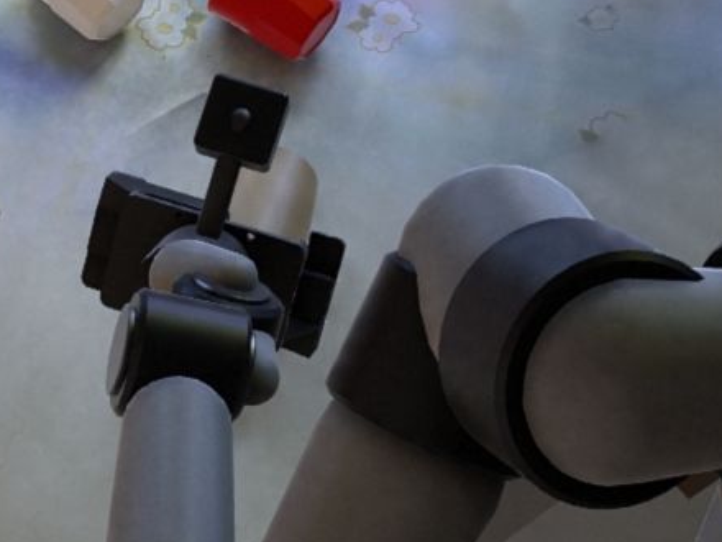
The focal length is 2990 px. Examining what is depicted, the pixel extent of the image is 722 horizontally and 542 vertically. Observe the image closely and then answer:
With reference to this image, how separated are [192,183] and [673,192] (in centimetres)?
30.0

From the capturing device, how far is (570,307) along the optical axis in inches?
41.28

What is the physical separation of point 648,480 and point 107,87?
0.857 metres

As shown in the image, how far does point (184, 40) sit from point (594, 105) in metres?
0.264

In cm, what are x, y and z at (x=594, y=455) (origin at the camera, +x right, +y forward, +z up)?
(8.2, 104.7, -6.5)

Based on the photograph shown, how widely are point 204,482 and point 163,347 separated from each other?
0.082 meters

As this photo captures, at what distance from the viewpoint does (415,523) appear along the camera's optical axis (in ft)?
3.794

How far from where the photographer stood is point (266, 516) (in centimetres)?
170.8

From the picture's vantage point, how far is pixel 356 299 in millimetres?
1798

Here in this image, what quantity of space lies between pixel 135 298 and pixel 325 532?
315 mm

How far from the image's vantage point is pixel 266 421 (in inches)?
68.64

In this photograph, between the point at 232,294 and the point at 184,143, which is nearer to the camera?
the point at 232,294

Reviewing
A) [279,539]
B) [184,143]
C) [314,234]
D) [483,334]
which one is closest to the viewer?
[483,334]

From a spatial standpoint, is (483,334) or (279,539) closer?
(483,334)

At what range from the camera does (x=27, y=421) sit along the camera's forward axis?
172.6 cm

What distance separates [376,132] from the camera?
1.869 m

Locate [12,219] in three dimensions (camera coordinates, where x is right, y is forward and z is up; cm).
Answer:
(-21.1, 180.3, 3.1)

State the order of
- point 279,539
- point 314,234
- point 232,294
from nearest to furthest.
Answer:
1. point 279,539
2. point 232,294
3. point 314,234

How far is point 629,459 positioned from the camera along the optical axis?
104.8 cm

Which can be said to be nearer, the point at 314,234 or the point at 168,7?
the point at 314,234

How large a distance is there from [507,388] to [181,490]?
342 millimetres

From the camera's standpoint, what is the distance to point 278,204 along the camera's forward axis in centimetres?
175.6

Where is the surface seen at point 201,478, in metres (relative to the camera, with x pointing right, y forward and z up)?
(-0.073, 1.370, -0.095)
